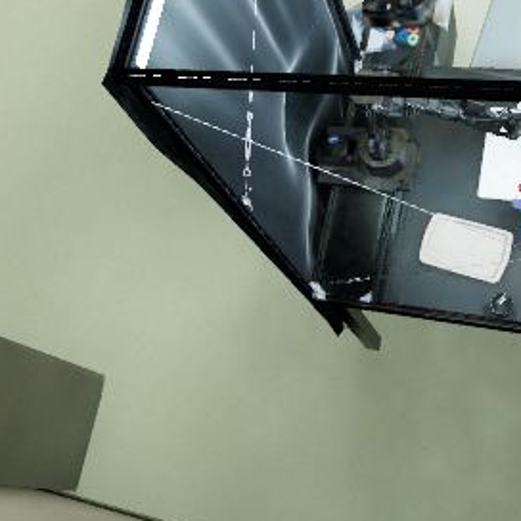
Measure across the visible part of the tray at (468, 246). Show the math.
Actual span: about 15.3 cm
Edges: (458, 273), (473, 222)
Span in pixels = sqrt((473 - 458)^2 + (273 - 222)^2) = 53 px
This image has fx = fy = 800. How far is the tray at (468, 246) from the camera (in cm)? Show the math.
Depth = focal length * actual span / span in pixels = 800 * 15.3 / 53 = 230.9 cm
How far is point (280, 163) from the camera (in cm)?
191.1
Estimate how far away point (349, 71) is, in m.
2.544
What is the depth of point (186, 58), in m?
1.426
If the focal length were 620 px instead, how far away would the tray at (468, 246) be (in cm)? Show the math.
Depth = focal length * actual span / span in pixels = 620 * 15.3 / 53 = 179.0 cm
